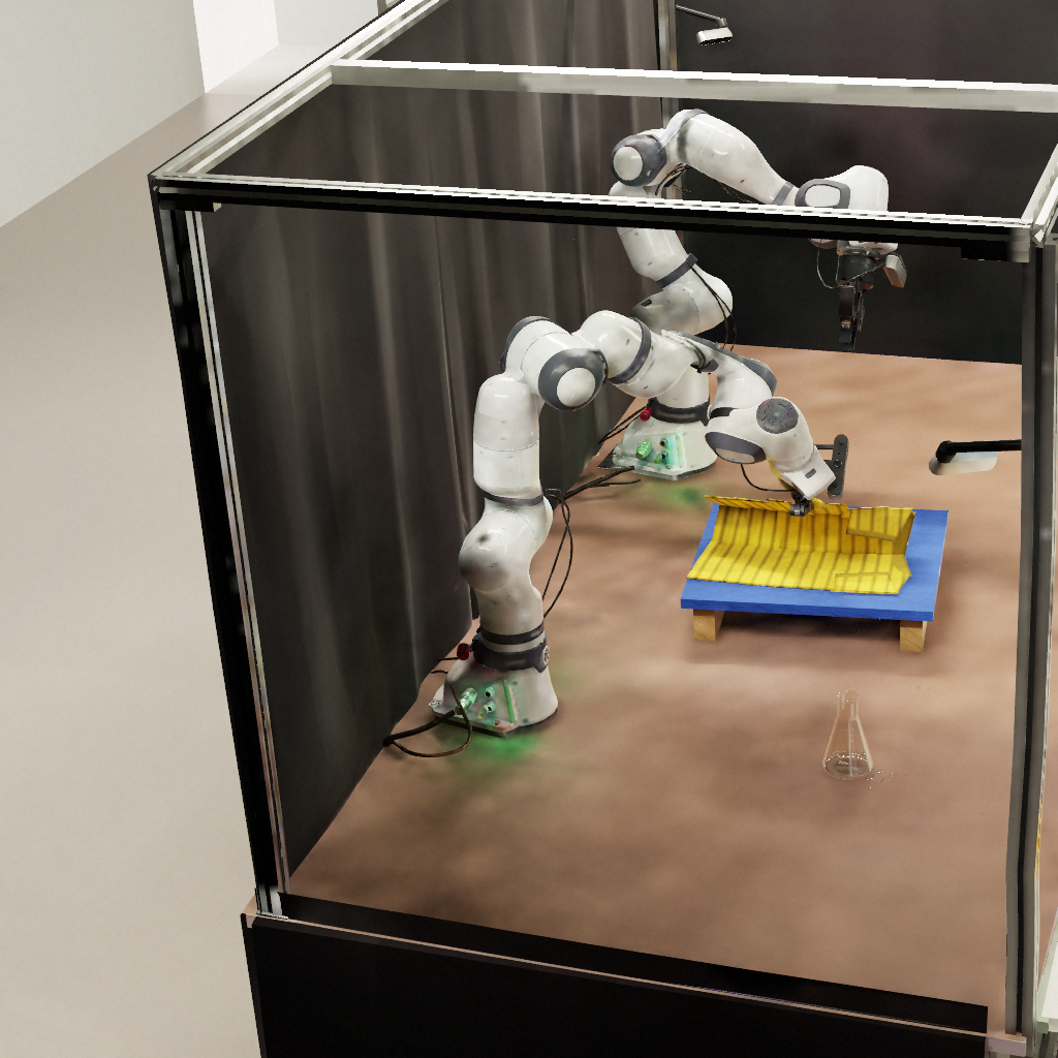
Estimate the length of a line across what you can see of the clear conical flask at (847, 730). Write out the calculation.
Real span ≈ 15.0 cm
Endpoints: (847, 690), (847, 780)
Span in the image = 780 - 690 = 90 px
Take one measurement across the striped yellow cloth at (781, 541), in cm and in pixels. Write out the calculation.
Real span ≈ 37.1 cm
Endpoints: (711, 537), (905, 550)
Span in the image = sqrt((905 - 711)^2 + (550 - 537)^2) = 194 px
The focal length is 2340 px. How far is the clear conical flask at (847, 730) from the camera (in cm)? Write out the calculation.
Distance from the camera = focal length * real span / span in the image = 2340 * 15.0 / 90 = 390.0 cm
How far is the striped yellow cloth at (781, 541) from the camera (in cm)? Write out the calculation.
Distance from the camera = focal length * real span / span in the image = 2340 * 37.1 / 194 = 447.5 cm
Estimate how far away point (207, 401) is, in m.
3.259
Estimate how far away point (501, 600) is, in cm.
398.1
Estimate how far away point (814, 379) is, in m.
5.396
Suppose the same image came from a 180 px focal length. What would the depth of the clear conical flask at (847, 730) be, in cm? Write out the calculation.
Distance from the camera = focal length * real span / span in the image = 180 * 15.0 / 90 = 30.0 cm
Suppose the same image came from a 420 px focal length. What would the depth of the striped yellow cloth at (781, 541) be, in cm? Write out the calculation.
Distance from the camera = focal length * real span / span in the image = 420 * 37.1 / 194 = 80.3 cm
